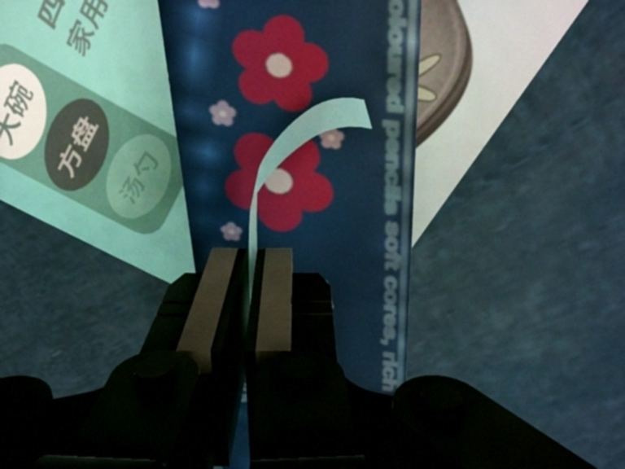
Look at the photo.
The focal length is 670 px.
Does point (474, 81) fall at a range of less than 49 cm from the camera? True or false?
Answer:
true
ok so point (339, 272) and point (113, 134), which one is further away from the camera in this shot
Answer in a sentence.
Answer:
Comparing point (339, 272) with point (113, 134), the object at greater depth is point (113, 134).
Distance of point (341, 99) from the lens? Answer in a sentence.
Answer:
In this image, the depth of point (341, 99) is roughly 12.6 cm.
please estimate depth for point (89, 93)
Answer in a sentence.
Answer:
Point (89, 93) lies at roughly 21.4 cm from the camera.
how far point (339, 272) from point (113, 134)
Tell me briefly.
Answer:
Straight-line distance, point (339, 272) to point (113, 134): 10.2 cm.
